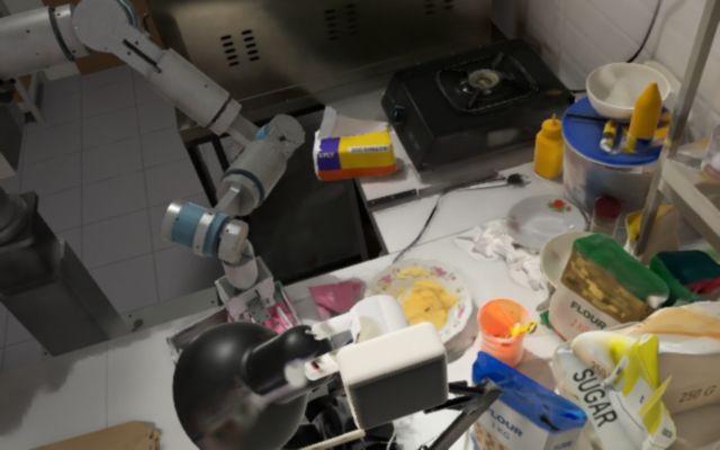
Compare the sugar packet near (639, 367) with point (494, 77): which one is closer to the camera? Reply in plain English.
The sugar packet near (639, 367) is nearer.
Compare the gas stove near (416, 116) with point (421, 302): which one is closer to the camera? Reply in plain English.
Point (421, 302) is nearer.
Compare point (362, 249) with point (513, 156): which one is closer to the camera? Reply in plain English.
Point (513, 156) is nearer.
